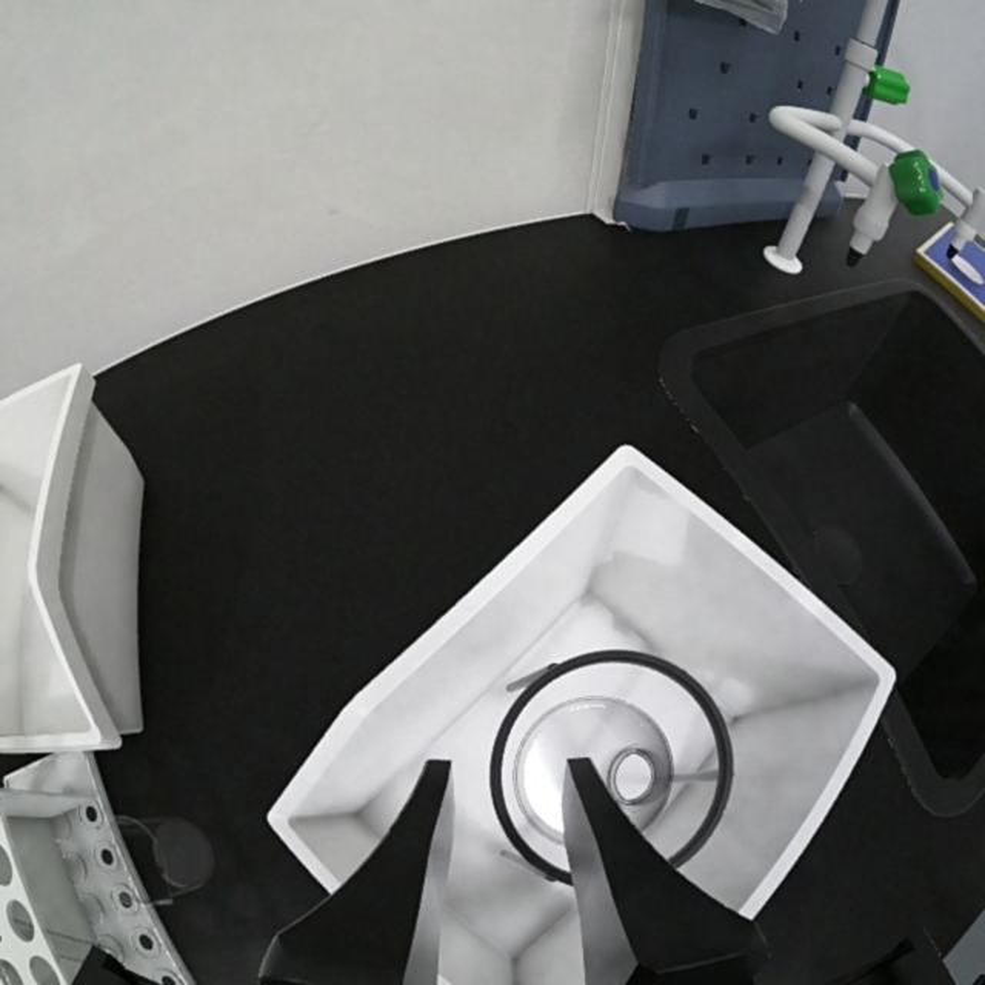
remaining stroke from the fingertips to the small clear glass beaker - 1.7 centimetres.
the black tripod stand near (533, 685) depth along approach from the fingertips - 3.4 centimetres.
Up/down to aim the gripper at the small clear glass beaker (camera frame) - Down.
the small clear glass beaker L/R of the jaws - Left.
